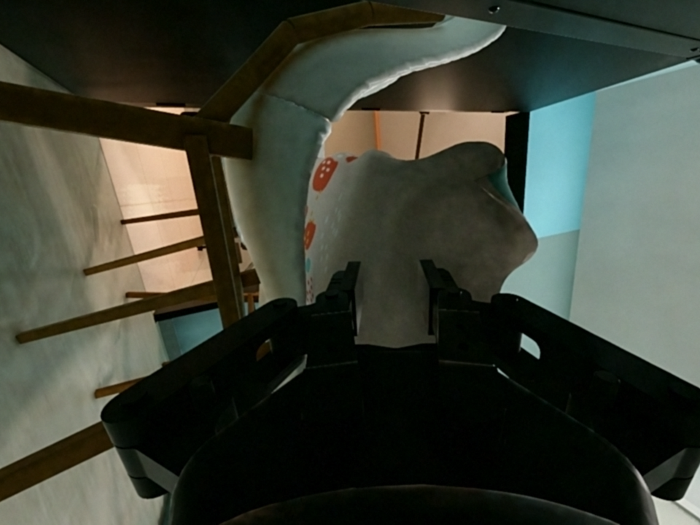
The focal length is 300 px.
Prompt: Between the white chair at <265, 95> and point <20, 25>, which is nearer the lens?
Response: the white chair at <265, 95>

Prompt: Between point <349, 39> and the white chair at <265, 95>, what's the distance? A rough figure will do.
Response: about 10 cm

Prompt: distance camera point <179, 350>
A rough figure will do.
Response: about 140 cm

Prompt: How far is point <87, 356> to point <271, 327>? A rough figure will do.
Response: about 94 cm

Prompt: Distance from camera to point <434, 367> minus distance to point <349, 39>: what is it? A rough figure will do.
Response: about -23 cm

